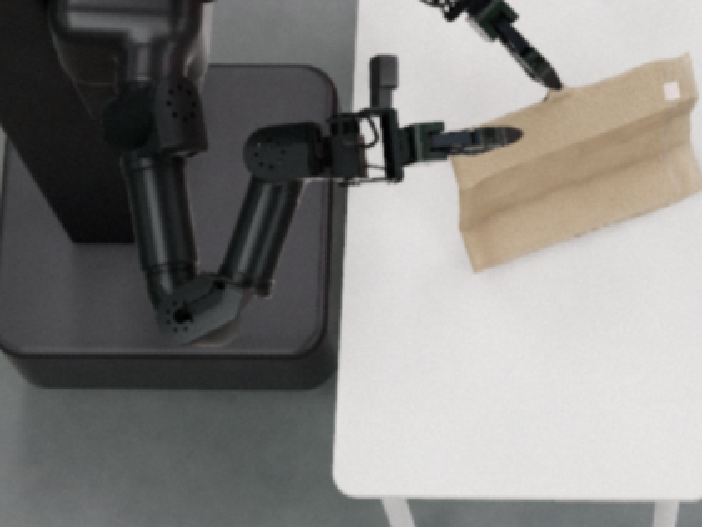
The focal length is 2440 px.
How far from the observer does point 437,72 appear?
4.043 metres

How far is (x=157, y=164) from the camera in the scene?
135.48 inches

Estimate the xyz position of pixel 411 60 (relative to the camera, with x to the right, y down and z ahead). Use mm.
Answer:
(100, -337, 4054)

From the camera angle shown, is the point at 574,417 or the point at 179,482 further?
the point at 179,482

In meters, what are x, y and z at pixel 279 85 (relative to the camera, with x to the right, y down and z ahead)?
(-0.133, -0.332, 4.574)

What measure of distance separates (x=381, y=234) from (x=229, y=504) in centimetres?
90.1

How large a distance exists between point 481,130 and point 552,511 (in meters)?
1.392

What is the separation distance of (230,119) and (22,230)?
0.434m

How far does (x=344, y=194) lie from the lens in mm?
4694

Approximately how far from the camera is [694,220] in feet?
12.850

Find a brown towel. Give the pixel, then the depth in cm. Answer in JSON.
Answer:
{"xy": [586, 154], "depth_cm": 381.2}

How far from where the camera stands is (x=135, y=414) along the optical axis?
15.504ft

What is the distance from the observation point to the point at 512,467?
3814 mm

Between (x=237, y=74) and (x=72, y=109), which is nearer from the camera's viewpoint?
(x=72, y=109)

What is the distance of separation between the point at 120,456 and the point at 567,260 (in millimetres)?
1174

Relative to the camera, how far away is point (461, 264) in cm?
393.1

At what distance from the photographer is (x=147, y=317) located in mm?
4452
